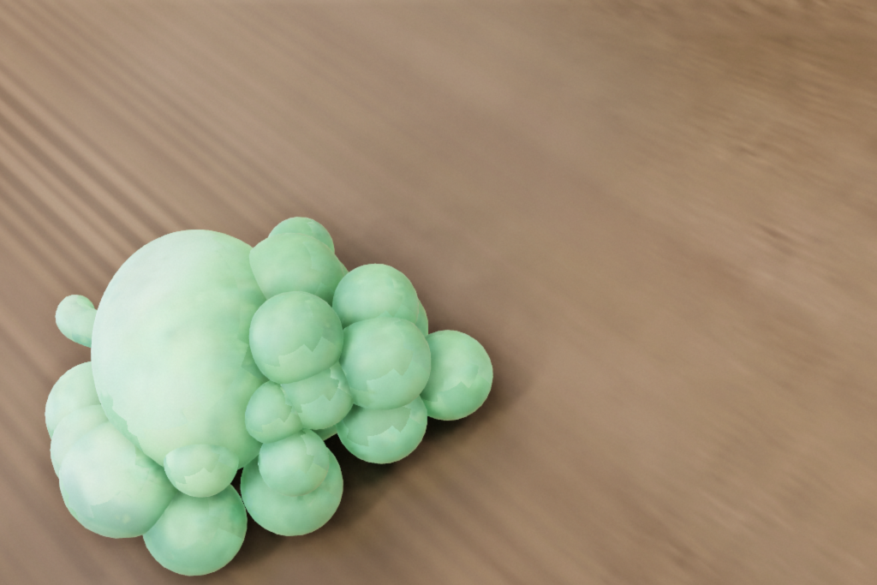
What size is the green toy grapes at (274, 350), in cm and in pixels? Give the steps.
Physical span ≈ 6.7 cm
Endpoints: (66, 507), (388, 265)
Span in pixels = √((388 − 66)² + (507 − 265)²) = 403 px
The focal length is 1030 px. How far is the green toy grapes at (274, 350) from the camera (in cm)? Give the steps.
Distance = focal length × physical span ÷ span in pixels = 1030 × 6.7 ÷ 403 = 17.1 cm
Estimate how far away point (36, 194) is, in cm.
23.6
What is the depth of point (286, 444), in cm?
16.5
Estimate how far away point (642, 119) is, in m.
0.19
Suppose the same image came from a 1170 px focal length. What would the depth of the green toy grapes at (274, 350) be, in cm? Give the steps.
Distance = focal length × physical span ÷ span in pixels = 1170 × 6.7 ÷ 403 = 19.5 cm
